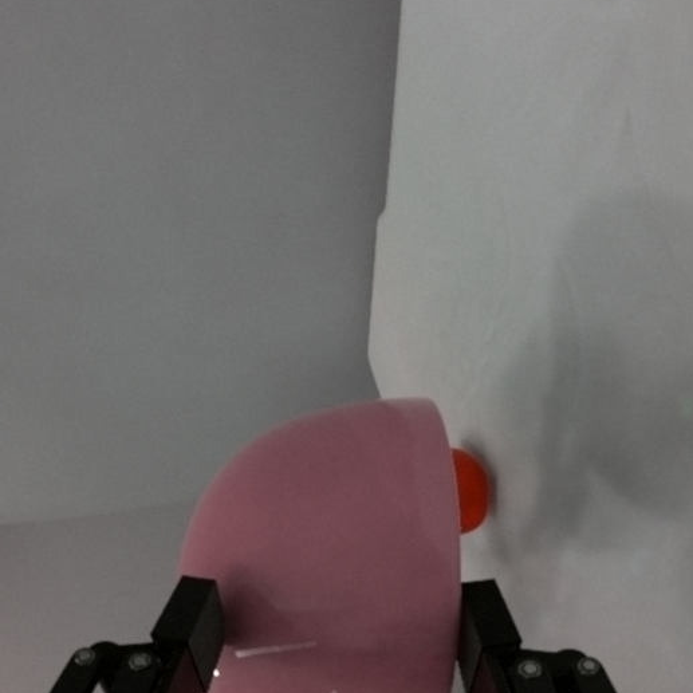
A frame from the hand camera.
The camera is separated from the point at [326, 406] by 110.7 centimeters.
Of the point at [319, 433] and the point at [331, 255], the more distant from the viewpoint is the point at [331, 255].
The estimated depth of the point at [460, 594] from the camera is 7.4 centimeters.
